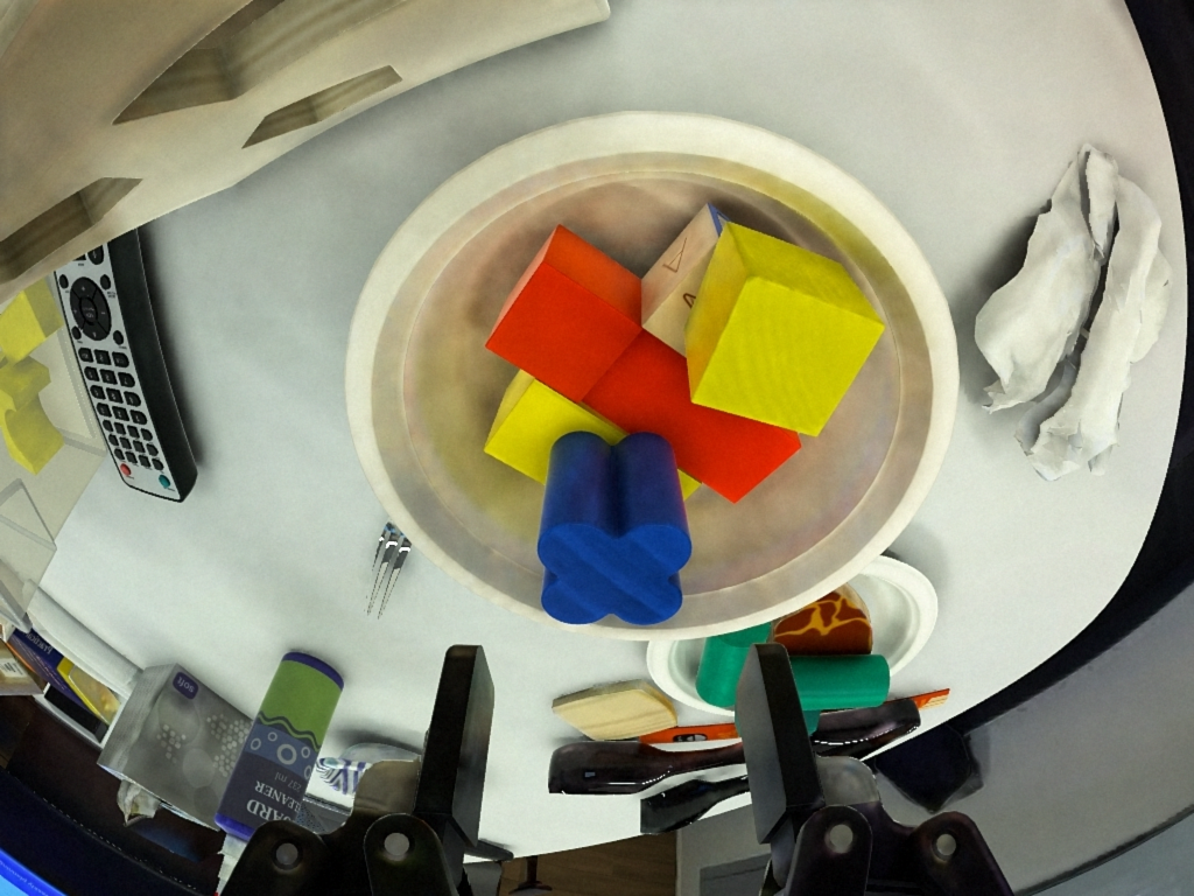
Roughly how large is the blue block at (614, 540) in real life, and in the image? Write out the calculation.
Physical size ≈ 4.6 cm
Endpoints: (613, 613), (616, 444)
Size in the image = √((616 − 613)² + (613 − 444)²) = 169 px
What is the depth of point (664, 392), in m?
0.145
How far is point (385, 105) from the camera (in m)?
0.135
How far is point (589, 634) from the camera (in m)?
0.175
